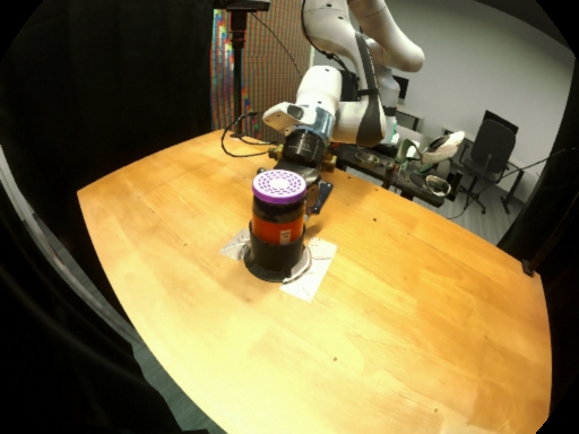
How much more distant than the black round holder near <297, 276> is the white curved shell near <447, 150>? Along the optical axis, the white curved shell near <447, 150> is offset behind the black round holder near <297, 276> by 21.9 cm.
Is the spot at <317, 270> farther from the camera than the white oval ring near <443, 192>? No
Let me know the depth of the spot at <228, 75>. The spot at <228, 75> sits 99.0 cm from the camera.
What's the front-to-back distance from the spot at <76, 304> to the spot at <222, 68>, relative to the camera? The front-to-back separation from the spot at <76, 304> back to the spot at <222, 68> is 41.7 cm.
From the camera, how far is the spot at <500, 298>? The spot at <500, 298> appears at a camera distance of 28.8 cm.
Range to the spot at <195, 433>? The depth of the spot at <195, 433> is 48.8 cm.
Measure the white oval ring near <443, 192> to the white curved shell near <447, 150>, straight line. Measured point to point, the white oval ring near <443, 192> and the white curved shell near <447, 150> are 13.2 cm apart.
